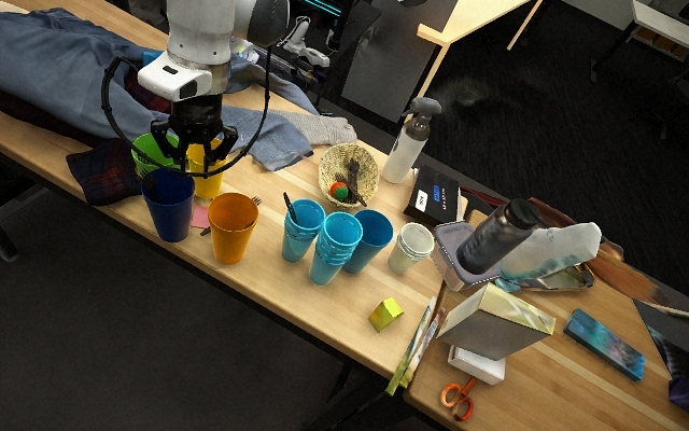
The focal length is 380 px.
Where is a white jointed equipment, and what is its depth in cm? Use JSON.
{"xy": [296, 43], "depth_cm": 154.5}
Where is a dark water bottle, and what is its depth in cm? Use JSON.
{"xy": [482, 249], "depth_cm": 82.7}
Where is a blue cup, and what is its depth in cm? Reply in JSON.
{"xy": [335, 232], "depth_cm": 77.7}
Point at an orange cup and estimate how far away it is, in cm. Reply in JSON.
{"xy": [237, 212], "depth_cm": 77.9}
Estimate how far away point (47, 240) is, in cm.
170.3
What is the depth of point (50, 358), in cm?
144.5
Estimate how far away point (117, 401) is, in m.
1.422
